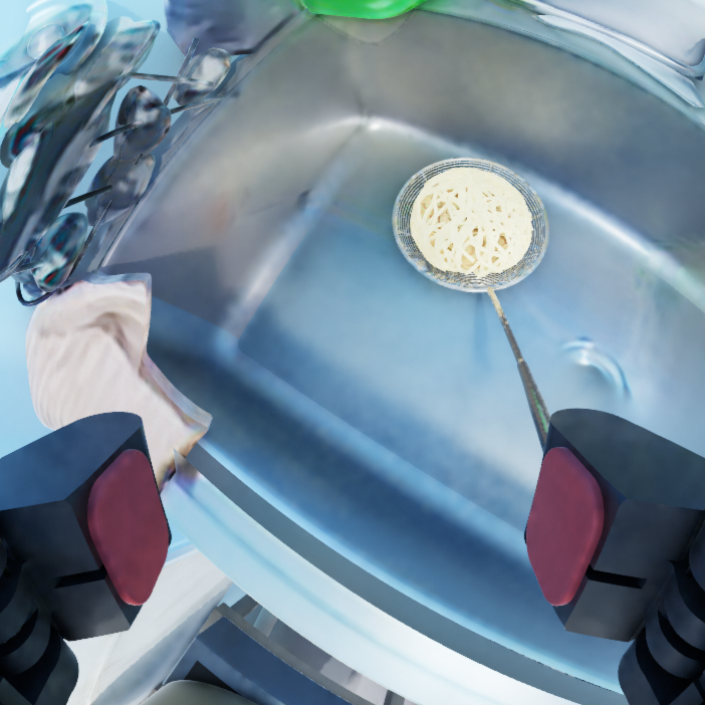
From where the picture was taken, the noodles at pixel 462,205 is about 35.4 centimeters away.
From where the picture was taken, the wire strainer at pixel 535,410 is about 23.0 centimeters away.
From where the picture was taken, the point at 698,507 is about 3.9 centimeters away.
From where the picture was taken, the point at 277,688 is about 43.6 centimeters away.
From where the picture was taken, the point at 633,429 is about 7.4 centimeters away.
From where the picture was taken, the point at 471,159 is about 38.8 centimeters away.
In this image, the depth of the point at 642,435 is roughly 7.0 centimeters.
